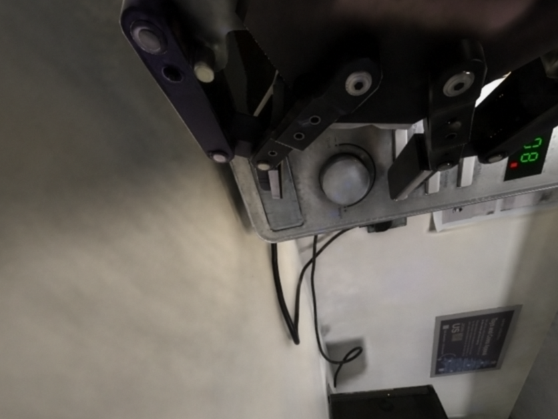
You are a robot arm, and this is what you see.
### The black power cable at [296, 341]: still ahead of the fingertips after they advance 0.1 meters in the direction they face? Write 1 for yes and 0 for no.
1

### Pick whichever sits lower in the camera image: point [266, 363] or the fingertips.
Point [266, 363]

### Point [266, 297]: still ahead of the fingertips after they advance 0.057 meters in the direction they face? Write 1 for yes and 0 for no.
1

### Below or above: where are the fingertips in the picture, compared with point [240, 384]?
Above

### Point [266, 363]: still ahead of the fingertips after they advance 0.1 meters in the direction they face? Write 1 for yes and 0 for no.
0

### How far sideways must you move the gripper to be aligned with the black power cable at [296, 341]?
Left 2.1 centimeters

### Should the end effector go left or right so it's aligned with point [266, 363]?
Left

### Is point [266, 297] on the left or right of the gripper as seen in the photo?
Left

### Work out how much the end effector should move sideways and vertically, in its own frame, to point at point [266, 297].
Left 5.2 centimeters, down 6.8 centimeters

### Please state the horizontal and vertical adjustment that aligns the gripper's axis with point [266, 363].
Left 4.8 centimeters, down 12.1 centimeters

